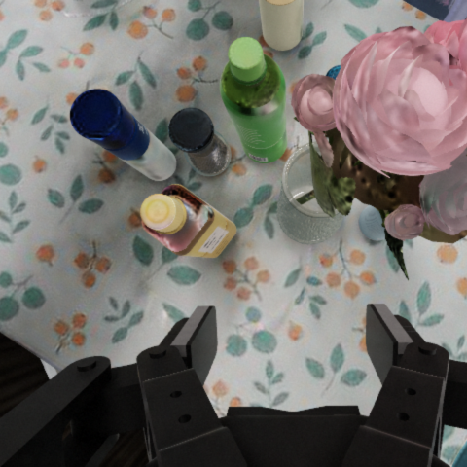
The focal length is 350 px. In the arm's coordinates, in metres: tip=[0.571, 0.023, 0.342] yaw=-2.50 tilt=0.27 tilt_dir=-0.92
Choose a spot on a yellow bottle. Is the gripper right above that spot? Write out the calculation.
Yellow bottle: pixel (217, 232)
Where the gripper would land: (291, 285)
Gap right in the image ≈ -0.079 m
Gap up in the image ≈ 0.064 m
Image right, in the arm's axes = (cos(yaw), sin(yaw)) = (cos(-2.50), sin(-2.50)) = (-0.801, -0.598)
Image up, in the arm's axes = (-sin(yaw), cos(yaw)) = (0.598, -0.801)
Move = gap right × image right + gap up × image up = -0.079 × (-0.801, -0.598) + 0.064 × (0.598, -0.801) = (0.102, -0.004) m
Goal = tip + move = (0.571, 0.023) + (0.102, -0.004) = (0.673, 0.019) m
Length of the move = √(0.102² + (-0.004)²) = 0.102 m
Lined up (within 0.02 m)? 0.102 ≥ 0.02, so no
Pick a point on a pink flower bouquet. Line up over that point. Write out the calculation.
Pink flower bouquet: pixel (403, 129)
Where the gripper would land: (291, 285)
Gap right in the image ≈ 0.048 m
Gap up in the image ≈ 0.083 m
Image right, in the arm's axes = (cos(yaw), sin(yaw)) = (cos(-2.50), sin(-2.50)) = (-0.801, -0.598)
Image up, in the arm's axes = (-sin(yaw), cos(yaw)) = (0.598, -0.801)
Move = gap right × image right + gap up × image up = 0.048 × (-0.801, -0.598) + 0.083 × (0.598, -0.801) = (0.011, -0.095) m
Goal = tip + move = (0.571, 0.023) + (0.011, -0.095) = (0.582, -0.072) m
Length of the move = √(0.011² + (-0.095)²) = 0.096 m
Lined up to begin with (within 0.02 m)? 0.096 ≥ 0.02, so no
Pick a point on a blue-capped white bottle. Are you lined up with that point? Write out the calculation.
Blue-capped white bottle: pixel (161, 166)
Where the gripper would land: (291, 285)
Gap right in the image ≈ -0.164 m
Gap up in the image ≈ 0.155 m
Image right, in the arm's axes = (cos(yaw), sin(yaw)) = (cos(-2.50), sin(-2.50)) = (-0.801, -0.598)
Image up, in the arm's axes = (-sin(yaw), cos(yaw)) = (0.598, -0.801)
Move = gap right × image right + gap up × image up = -0.164 × (-0.801, -0.598) + 0.155 × (0.598, -0.801) = (0.224, -0.026) m
Goal = tip + move = (0.571, 0.023) + (0.224, -0.026) = (0.795, -0.003) m
Length of the move = √(0.224² + (-0.026)²) = 0.226 m
Lined up (within 0.02 m)? 0.226 ≥ 0.02, so no
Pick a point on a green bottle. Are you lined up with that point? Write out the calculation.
Green bottle: pixel (266, 134)
Where the gripper would land: (291, 285)
Gap right in the image ≈ -0.025 m
Gap up in the image ≈ 0.169 m
Image right, in the arm's axes = (cos(yaw), sin(yaw)) = (cos(-2.50), sin(-2.50)) = (-0.801, -0.598)
Image up, in the arm's axes = (-sin(yaw), cos(yaw)) = (0.598, -0.801)
Move = gap right × image right + gap up × image up = -0.025 × (-0.801, -0.598) + 0.169 × (0.598, -0.801) = (0.121, -0.120) m
Goal = tip + move = (0.571, 0.023) + (0.121, -0.120) = (0.692, -0.097) m
Length of the move = √(0.121² + (-0.120)²) = 0.170 m
Lined up (within 0.02 m)? 0.170 ≥ 0.02, so no
